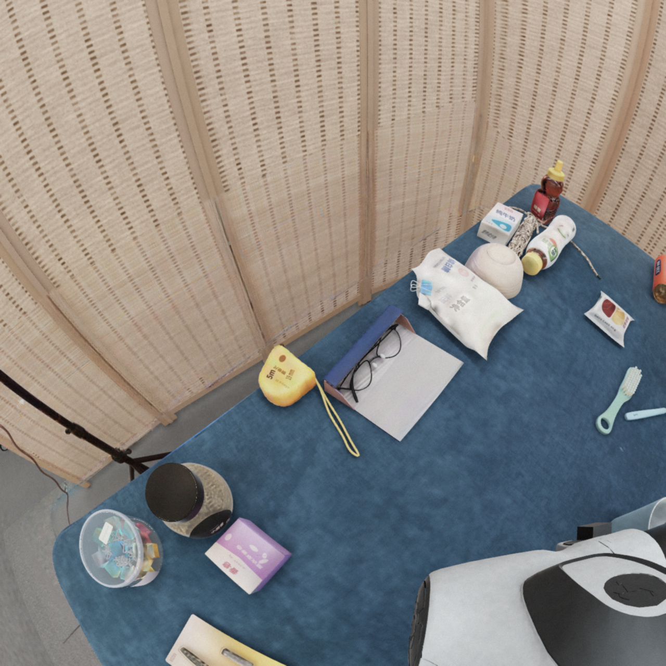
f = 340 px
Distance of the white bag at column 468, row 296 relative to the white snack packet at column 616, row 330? 310 mm
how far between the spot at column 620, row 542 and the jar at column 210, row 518 371 mm
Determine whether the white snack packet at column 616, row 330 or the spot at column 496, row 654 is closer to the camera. the spot at column 496, row 654
